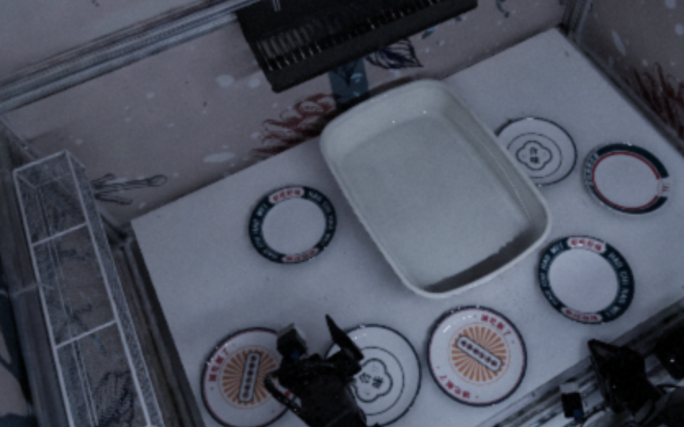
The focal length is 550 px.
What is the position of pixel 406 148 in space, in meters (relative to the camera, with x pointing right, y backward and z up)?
(0.148, -1.197, 0.145)

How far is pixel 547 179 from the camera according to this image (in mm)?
1113

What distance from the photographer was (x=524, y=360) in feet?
3.086

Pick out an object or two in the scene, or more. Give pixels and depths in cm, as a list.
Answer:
- white bin (442, 215): 110.9 cm
- dark rimmed white plate (632, 185): 108.6 cm
- green rimmed white plate (591, 295): 99.0 cm
- white wire mesh basket (71, 421): 64.6 cm

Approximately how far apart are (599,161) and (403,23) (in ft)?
1.798

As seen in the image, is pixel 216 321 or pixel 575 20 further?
pixel 575 20

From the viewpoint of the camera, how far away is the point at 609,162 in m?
1.118

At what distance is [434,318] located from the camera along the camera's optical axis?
3.332 ft

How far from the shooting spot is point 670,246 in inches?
40.18

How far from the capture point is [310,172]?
1.202 metres

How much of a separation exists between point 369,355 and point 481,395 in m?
0.211

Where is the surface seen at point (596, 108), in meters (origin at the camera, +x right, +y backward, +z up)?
(0.586, -1.193, 0.240)

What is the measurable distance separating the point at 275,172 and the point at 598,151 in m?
0.699

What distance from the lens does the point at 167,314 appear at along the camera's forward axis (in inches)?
42.85

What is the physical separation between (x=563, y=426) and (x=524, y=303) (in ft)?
0.728

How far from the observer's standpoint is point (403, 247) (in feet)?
3.564

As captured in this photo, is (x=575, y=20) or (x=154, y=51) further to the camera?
(x=575, y=20)

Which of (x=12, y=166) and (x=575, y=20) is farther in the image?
(x=575, y=20)
